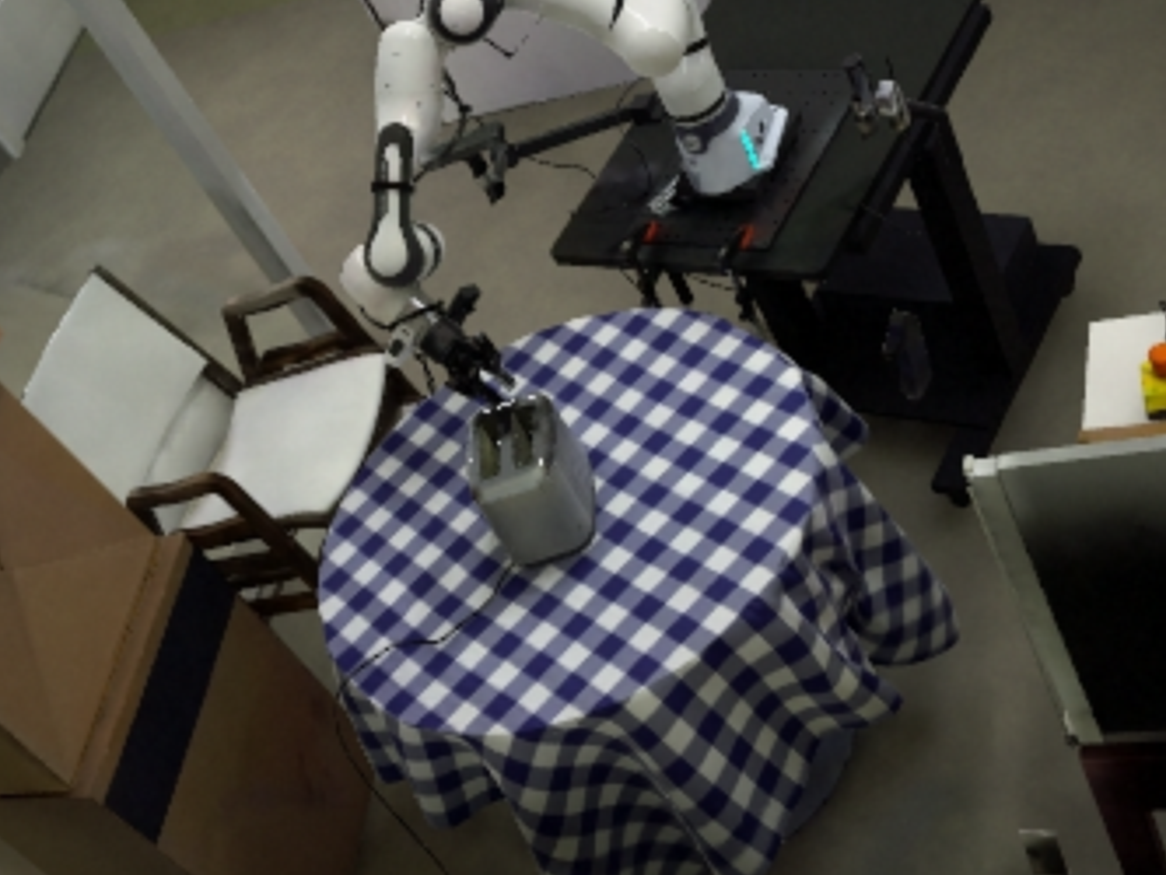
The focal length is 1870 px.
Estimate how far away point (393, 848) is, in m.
3.813
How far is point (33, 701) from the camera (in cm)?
310.6
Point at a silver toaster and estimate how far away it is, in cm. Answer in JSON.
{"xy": [505, 474], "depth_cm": 294.1}
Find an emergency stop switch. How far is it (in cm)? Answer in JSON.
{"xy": [1164, 369], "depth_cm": 270.4}
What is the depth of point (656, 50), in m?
2.998
